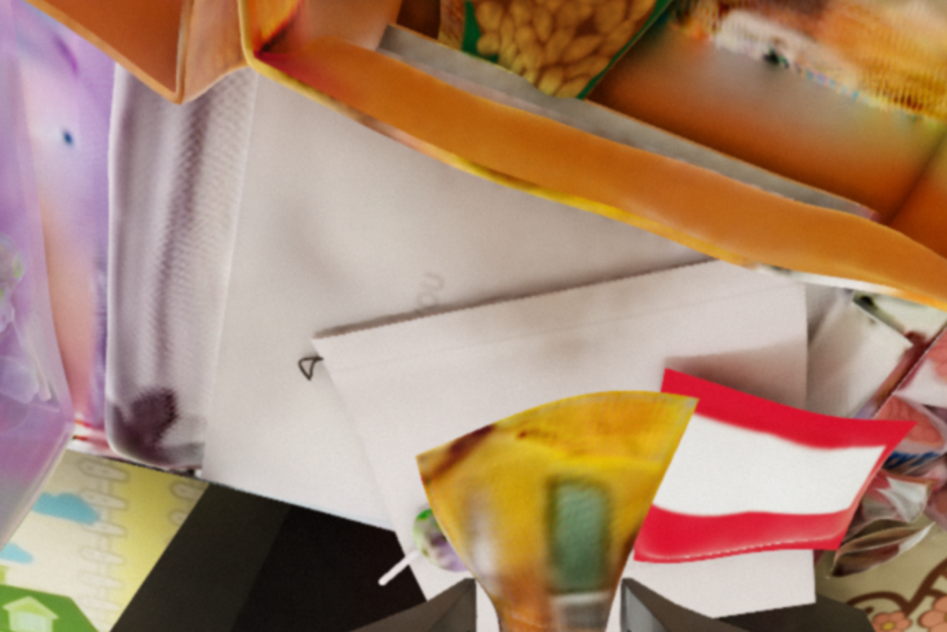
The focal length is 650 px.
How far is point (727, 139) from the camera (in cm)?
21.0
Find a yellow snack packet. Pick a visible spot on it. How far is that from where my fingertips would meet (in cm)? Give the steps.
Where the fingertips would meet: pixel (548, 601), depth ≈ 17.0 cm
Yellow snack packet: pixel (567, 500), depth ≈ 14.7 cm
Ahead = object depth − fingertip depth = 14.7 − 17.0 = -2.3 cm
Right of the fingertips ≈ 0.4 cm
Down from the fingertips ≈ -3.1 cm
Total distance = √(ahead² + right² + down²) = √((-2.3)² + 0.4² + (-3.1)²) = 3.9 cm
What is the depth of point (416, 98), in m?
0.139
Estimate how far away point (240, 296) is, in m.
0.220
